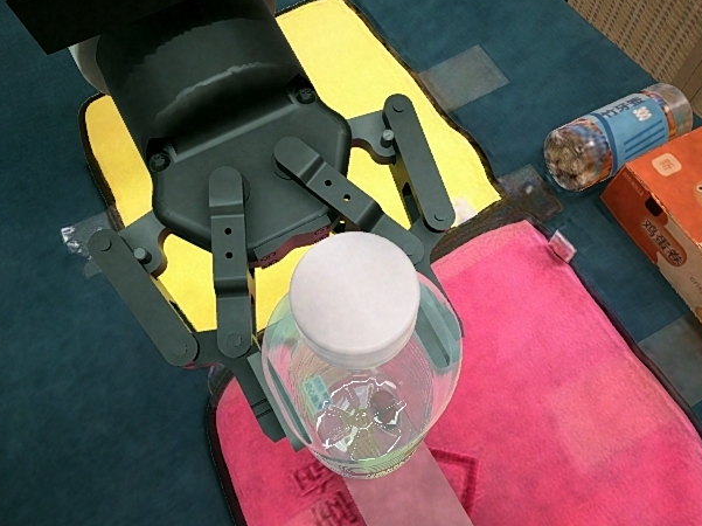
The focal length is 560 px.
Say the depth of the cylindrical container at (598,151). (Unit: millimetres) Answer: 424 millimeters
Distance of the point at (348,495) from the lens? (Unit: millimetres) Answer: 370 millimeters
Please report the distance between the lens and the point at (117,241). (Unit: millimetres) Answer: 204 millimeters
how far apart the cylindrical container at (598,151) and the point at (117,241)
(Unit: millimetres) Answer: 360 millimeters
